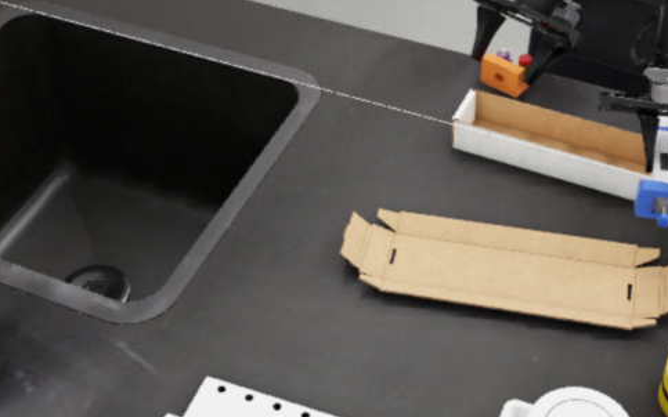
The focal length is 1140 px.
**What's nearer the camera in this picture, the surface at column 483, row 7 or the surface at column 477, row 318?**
The surface at column 477, row 318 is in front.

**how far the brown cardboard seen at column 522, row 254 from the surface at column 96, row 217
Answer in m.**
Just about 0.80 meters.

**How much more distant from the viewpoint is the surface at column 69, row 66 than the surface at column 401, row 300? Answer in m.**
The surface at column 69, row 66 is farther by 0.47 meters.

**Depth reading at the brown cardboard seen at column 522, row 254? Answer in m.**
I'd estimate 1.36 meters.

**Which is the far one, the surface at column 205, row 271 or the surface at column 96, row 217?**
That would be the surface at column 96, row 217.

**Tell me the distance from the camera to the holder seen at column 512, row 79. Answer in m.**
It's about 1.54 meters away.

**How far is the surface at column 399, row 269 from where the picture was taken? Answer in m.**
Looks like 1.35 meters.

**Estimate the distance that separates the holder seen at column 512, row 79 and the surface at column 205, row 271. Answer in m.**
Approximately 0.50 meters.

